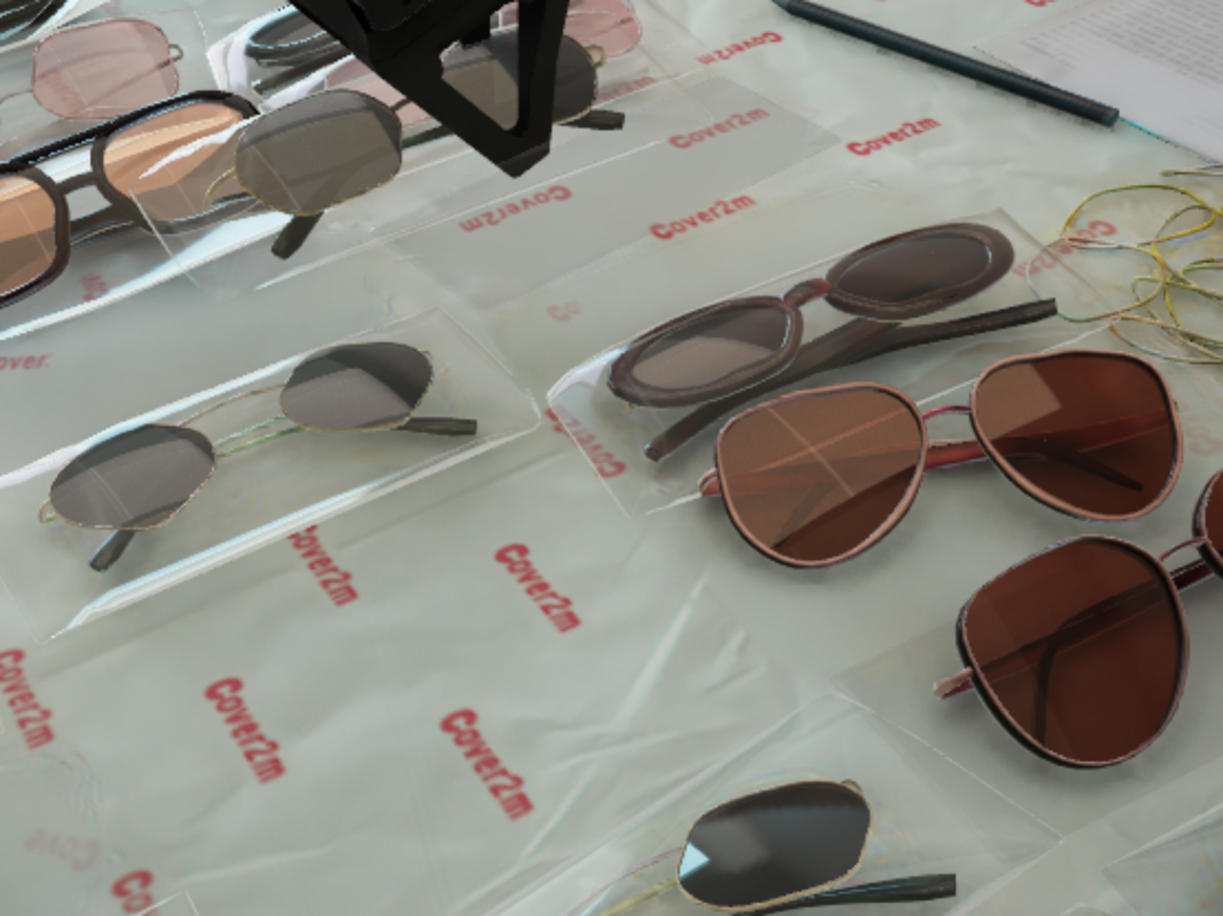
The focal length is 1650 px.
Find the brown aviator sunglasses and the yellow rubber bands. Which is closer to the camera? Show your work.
Brown aviator sunglasses: at (1096, 440), depth ≈ 47.4 cm
Yellow rubber bands: at (1144, 301), depth ≈ 54.5 cm
Depths: 47.4 < 54.5
Closer to the camera: brown aviator sunglasses
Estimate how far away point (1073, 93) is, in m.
0.64
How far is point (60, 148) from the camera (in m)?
0.59
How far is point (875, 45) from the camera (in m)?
0.69
